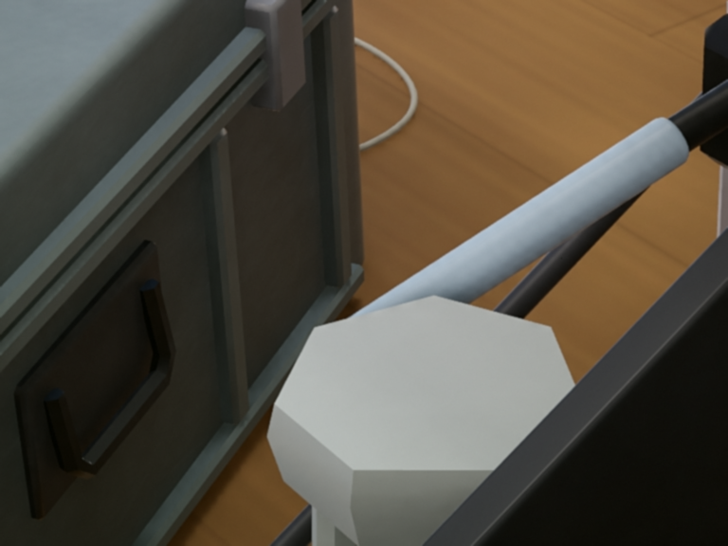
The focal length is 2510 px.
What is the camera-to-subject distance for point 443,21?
187.0 cm

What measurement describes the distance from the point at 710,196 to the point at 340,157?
294mm

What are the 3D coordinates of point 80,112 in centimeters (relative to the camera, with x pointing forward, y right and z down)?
(118.5, -13.4, -7.6)

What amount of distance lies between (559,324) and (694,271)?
902 mm

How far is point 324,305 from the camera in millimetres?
1513

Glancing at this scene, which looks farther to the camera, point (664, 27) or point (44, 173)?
point (664, 27)

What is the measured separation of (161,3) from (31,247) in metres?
0.16

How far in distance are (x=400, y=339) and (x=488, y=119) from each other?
967 mm

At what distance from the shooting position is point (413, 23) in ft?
6.13

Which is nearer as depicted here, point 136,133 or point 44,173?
point 44,173

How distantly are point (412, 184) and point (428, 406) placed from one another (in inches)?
36.35

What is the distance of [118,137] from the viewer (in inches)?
48.35

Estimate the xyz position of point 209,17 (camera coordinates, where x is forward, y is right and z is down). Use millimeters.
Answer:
(1301, -80, -133)

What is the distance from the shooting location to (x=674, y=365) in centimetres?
62.5

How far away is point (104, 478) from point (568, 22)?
706mm

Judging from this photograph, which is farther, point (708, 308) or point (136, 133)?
point (136, 133)

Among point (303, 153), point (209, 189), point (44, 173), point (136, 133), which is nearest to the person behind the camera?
point (44, 173)

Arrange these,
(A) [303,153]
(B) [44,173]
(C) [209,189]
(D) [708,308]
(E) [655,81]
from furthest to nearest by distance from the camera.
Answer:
(E) [655,81] → (A) [303,153] → (C) [209,189] → (B) [44,173] → (D) [708,308]

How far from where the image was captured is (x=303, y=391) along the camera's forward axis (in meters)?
0.77

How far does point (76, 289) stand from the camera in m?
1.22

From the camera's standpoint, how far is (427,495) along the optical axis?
0.74m

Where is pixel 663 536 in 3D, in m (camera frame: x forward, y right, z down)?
(0.654, 0.078, 0.069)

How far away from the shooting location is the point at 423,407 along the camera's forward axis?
2.489 feet
